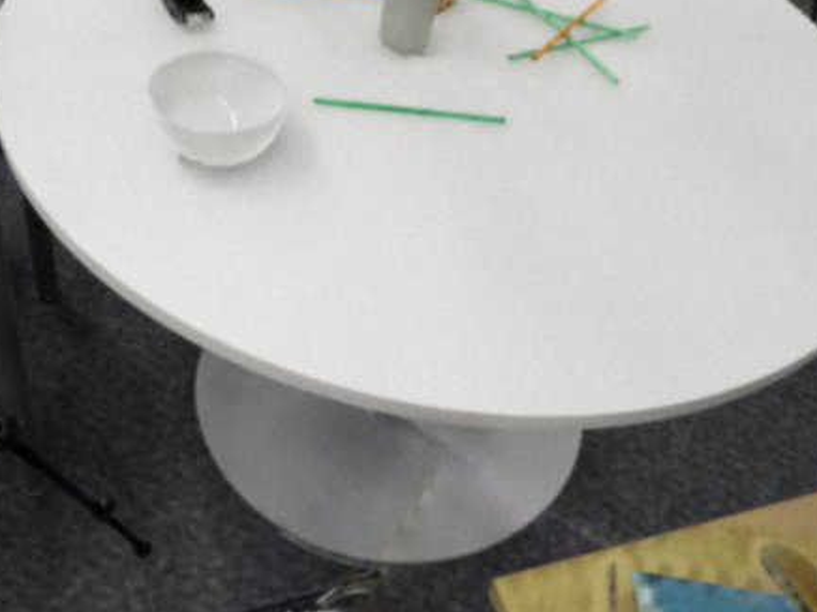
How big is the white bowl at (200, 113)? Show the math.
Real size ≈ 14.6 cm
Edges: (148, 107), (286, 107)
Size in the image = 286 - 148 = 138 px
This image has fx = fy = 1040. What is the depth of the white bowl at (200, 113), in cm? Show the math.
Distance = focal length · real size / size in the image = 1040 · 14.6 / 138 = 110.0 cm
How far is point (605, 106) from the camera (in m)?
1.37
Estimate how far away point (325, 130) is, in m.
1.25
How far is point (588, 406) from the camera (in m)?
1.01
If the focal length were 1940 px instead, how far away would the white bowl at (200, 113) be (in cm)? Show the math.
Distance = focal length · real size / size in the image = 1940 · 14.6 / 138 = 205.2 cm
